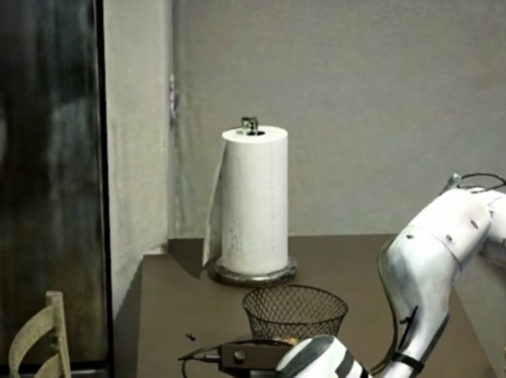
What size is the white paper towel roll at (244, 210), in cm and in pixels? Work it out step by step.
Real size ≈ 28.8 cm
Edges: (244, 134), (244, 273)
Size in the image = 273 - 134 = 139 px
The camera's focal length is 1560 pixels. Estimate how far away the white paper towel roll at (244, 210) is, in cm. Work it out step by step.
Distance = focal length · real size / size in the image = 1560 · 28.8 / 139 = 323.2 cm
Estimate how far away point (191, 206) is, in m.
4.064
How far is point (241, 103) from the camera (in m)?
3.989
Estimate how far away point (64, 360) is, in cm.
305.7
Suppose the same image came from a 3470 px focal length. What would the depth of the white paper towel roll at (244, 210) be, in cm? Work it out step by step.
Distance = focal length · real size / size in the image = 3470 · 28.8 / 139 = 719.0 cm
